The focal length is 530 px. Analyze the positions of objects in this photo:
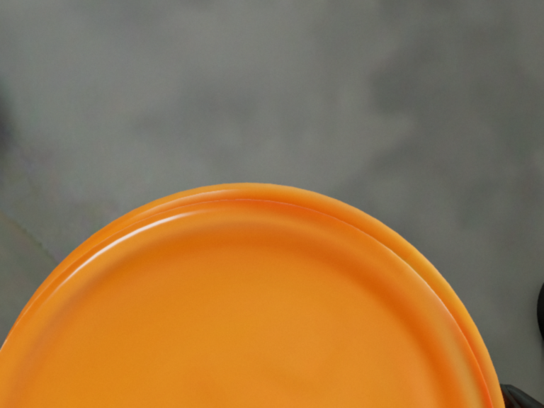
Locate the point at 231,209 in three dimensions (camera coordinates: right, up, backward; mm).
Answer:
(-6, -1, -83)

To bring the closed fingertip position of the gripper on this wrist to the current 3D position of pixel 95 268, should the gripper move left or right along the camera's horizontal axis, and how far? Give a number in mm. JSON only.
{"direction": "left", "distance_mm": 22}

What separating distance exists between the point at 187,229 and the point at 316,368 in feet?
0.094

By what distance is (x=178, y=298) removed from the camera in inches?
3.10

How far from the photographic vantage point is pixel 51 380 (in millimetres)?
73

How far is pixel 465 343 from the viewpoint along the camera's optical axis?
80 millimetres

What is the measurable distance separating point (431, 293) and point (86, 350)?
5.2 cm

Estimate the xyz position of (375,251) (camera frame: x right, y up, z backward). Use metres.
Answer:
(0.016, -0.007, -0.084)

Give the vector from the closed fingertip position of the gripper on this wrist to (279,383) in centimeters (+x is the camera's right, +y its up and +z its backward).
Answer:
(0.5, 1.1, 2.0)

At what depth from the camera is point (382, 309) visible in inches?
3.23

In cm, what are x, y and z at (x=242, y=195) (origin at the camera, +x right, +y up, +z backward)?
(-0.5, 0.2, -9.7)

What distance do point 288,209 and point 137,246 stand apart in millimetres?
24

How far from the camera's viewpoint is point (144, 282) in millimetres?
79

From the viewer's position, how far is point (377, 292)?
83mm

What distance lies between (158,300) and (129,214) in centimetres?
2.3

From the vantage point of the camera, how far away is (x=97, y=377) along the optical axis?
74 millimetres

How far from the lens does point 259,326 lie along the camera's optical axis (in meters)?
0.079

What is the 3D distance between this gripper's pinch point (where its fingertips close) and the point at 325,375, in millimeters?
25

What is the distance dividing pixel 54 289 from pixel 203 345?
0.023 m

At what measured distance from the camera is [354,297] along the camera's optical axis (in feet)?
0.269
